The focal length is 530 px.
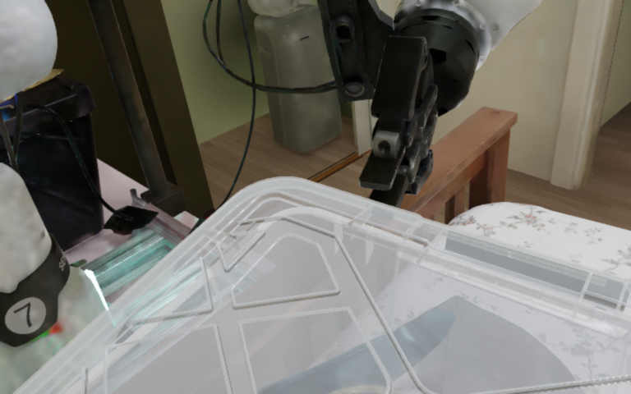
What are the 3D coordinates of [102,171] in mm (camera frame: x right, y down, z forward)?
(-418, -49, 1041)

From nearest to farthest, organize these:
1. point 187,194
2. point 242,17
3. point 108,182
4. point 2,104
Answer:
point 242,17
point 2,104
point 108,182
point 187,194

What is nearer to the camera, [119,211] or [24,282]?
[24,282]

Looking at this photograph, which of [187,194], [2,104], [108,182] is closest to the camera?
[2,104]

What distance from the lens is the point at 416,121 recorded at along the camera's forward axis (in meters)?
0.374

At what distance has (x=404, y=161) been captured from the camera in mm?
444

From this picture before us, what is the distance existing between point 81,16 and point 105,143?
1.324ft

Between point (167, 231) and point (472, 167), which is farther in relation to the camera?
point (472, 167)

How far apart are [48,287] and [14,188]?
0.314ft

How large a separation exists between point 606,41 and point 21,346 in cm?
210.2

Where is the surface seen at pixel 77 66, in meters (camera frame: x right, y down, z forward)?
(-0.727, -0.398, 1.622)

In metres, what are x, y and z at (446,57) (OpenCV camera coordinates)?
(0.100, -0.106, 0.404)

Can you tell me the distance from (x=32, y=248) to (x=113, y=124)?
54.60 inches

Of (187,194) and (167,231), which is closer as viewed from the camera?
(167,231)

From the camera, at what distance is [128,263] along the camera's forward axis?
0.734 metres

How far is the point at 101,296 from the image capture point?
1.872ft

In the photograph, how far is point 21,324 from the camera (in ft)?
1.538

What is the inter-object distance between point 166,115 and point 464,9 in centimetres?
158.8

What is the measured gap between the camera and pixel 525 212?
852 millimetres

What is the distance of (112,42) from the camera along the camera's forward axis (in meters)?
0.725

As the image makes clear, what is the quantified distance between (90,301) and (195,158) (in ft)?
4.941

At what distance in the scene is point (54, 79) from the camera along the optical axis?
777mm

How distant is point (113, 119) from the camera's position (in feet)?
5.755
